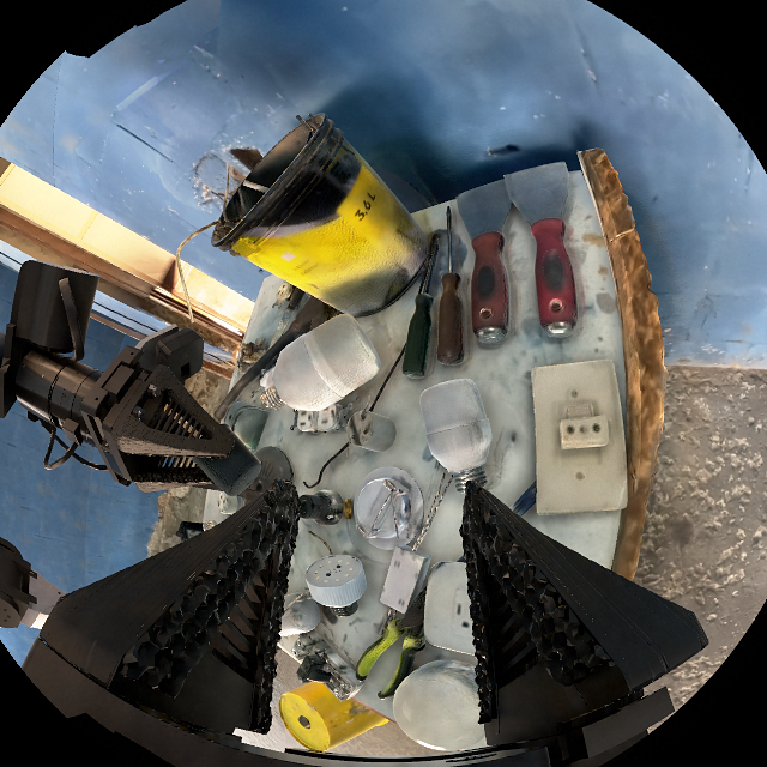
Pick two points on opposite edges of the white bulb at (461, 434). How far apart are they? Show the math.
Real size: about 4.6 cm
Opposite edges: (429, 444), (489, 427)
Size in pixels = sqrt((489 - 429)^2 + (444 - 427)^2) = 62 px
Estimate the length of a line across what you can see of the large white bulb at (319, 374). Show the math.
Real size: about 7.5 cm
Opposite edges: (296, 339), (338, 401)
Size in pixels = sqrt((338 - 296)^2 + (401 - 339)^2) = 75 px
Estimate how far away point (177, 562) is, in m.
0.043
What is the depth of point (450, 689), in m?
0.152
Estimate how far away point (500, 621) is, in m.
0.063
